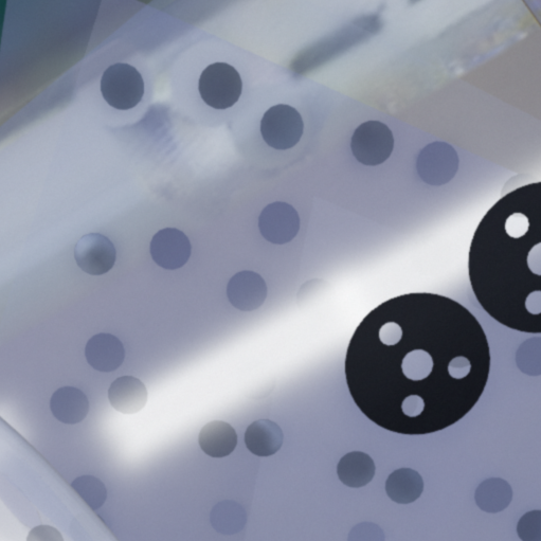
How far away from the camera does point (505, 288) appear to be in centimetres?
19.0

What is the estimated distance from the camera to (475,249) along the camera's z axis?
0.189 m

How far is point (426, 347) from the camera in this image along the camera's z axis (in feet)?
0.624

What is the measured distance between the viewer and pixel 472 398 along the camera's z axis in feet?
0.626
